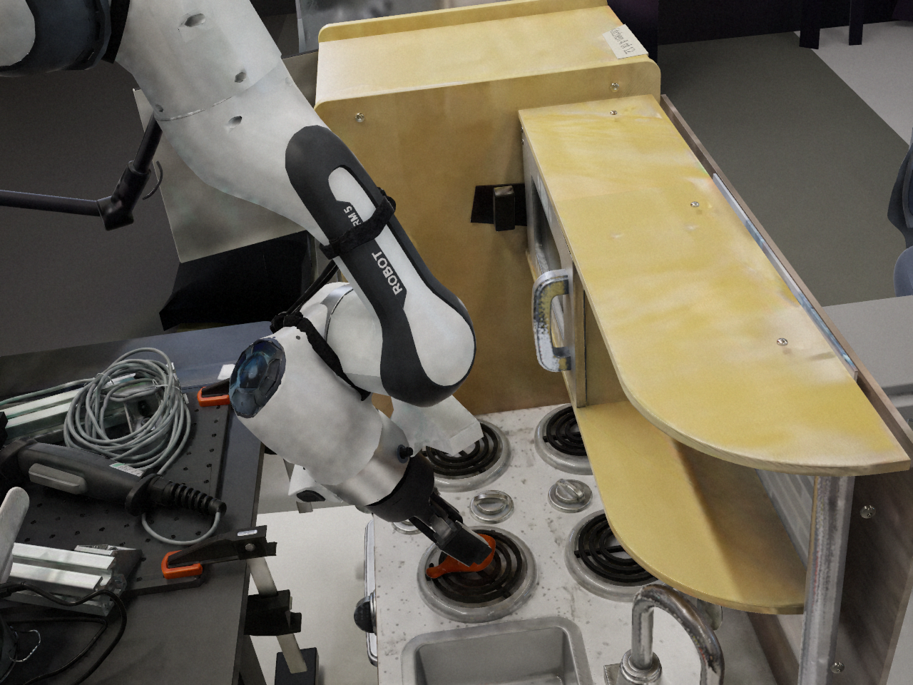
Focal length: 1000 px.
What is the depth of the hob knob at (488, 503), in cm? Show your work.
Actual span ≈ 4.1 cm
Endpoints: (473, 503), (508, 503)
Span in the image = 508 - 473 = 35 px
Distance from the camera = focal length * actual span / span in the image = 1000 * 4.1 / 35 = 117.1 cm
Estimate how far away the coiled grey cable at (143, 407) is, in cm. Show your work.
Actual span ≈ 12.3 cm
Endpoints: (82, 388), (183, 421)
Span in the image = sqrt((183 - 82)^2 + (421 - 388)^2) = 106 px
Distance from the camera = focal length * actual span / span in the image = 1000 * 12.3 / 106 = 116.0 cm
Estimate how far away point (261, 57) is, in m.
0.75
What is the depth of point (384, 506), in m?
0.95
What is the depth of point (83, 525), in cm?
101.7
